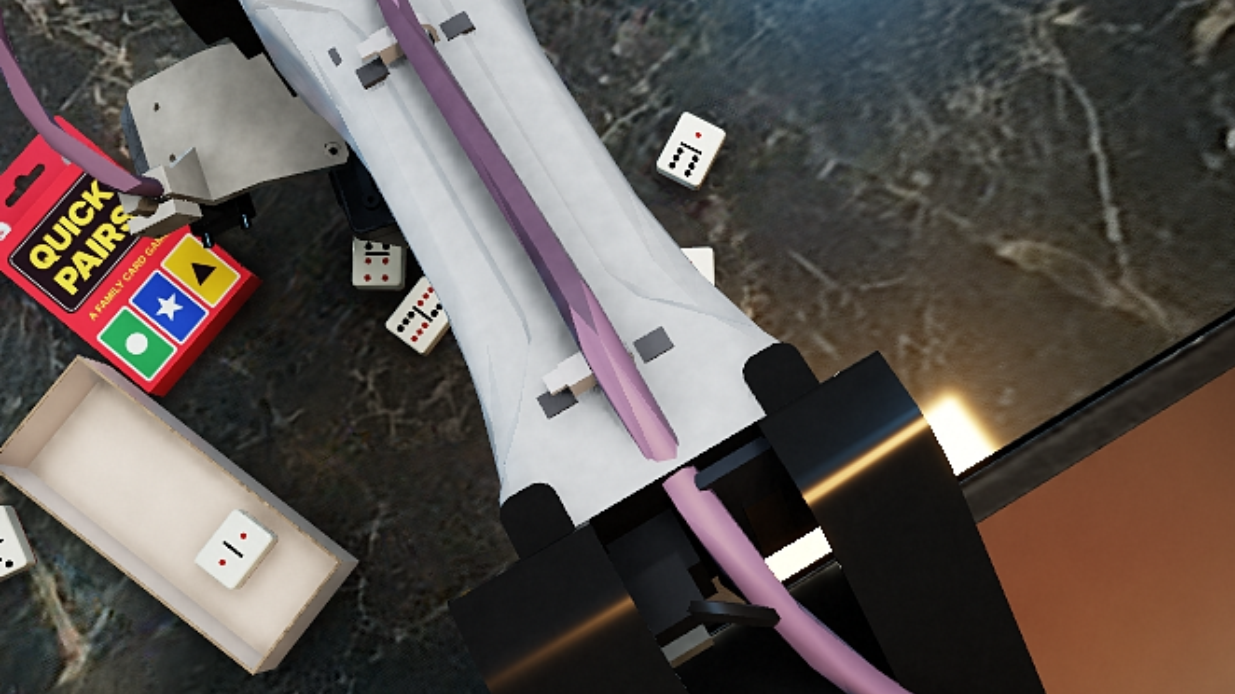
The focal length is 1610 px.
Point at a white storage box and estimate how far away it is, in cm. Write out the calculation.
Location: (163, 472)
Edges: (36, 404), (311, 622)
Apparent size = sqrt((311 - 36)^2 + (622 - 404)^2) = 351 px
Actual size ≈ 15.1 cm
Distance = focal length * actual size / apparent size = 1610 * 15.1 / 351 = 69.3 cm
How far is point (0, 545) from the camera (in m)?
0.698
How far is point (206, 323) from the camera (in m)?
0.707
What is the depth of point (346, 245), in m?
0.734
